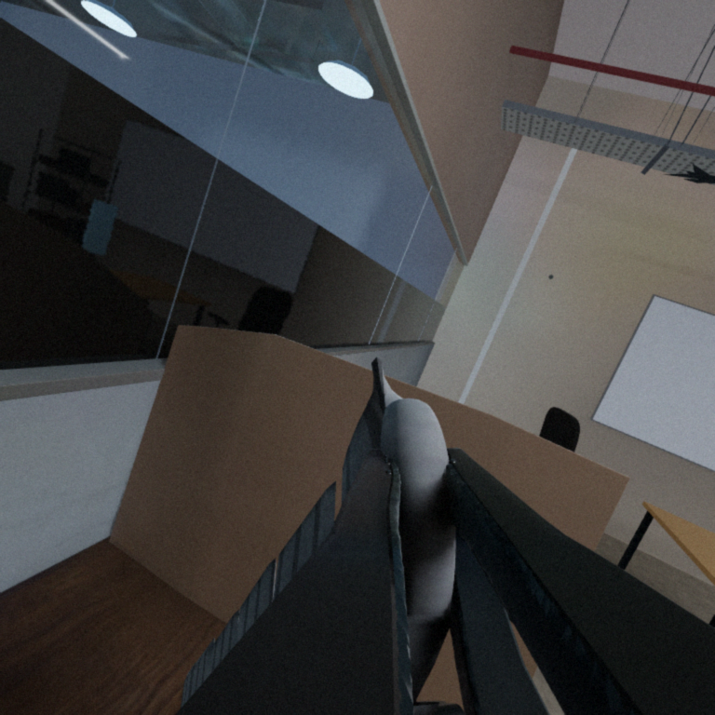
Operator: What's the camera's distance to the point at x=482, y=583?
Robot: About 0.074 m.
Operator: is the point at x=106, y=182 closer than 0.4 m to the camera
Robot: No.
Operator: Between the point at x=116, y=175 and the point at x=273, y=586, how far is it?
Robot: About 0.644 m.
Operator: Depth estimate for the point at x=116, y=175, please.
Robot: About 0.627 m.
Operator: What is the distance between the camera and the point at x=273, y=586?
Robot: About 0.216 m.
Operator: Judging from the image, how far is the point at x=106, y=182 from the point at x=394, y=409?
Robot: About 0.699 m.
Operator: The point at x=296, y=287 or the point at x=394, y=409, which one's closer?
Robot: The point at x=394, y=409.
